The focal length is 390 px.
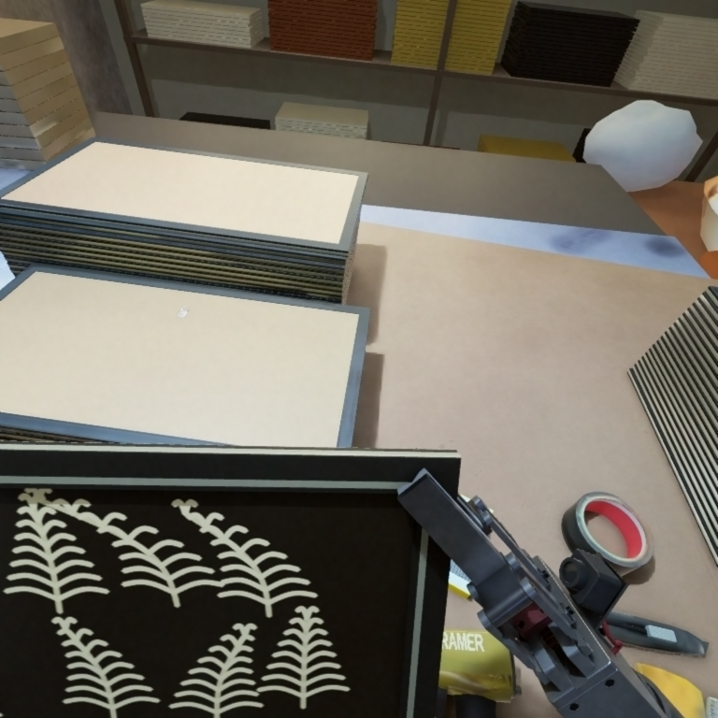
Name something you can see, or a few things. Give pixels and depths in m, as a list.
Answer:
- tape roll (626, 517): 0.548 m
- grey utility knife (670, 640): 0.462 m

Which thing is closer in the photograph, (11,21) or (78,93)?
(11,21)

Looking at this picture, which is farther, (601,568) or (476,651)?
(476,651)

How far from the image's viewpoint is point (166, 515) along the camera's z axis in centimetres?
22.0

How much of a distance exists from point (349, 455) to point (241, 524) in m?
0.074

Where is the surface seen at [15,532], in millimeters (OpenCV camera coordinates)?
(-190, 96, 218)

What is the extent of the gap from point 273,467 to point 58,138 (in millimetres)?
1516

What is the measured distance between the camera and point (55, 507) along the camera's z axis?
0.216 m

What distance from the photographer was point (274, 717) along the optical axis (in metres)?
0.253

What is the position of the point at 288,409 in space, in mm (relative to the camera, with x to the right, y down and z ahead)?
(-93, 66, 522)

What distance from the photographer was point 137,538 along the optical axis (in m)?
0.222

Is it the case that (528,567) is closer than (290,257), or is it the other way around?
(528,567)

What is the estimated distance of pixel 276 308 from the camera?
659 mm

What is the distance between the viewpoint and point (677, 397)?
65.6 cm

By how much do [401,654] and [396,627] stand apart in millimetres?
21

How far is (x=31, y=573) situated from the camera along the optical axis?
22.4cm

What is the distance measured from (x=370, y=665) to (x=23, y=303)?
27.82 inches

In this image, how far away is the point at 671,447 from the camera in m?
0.652
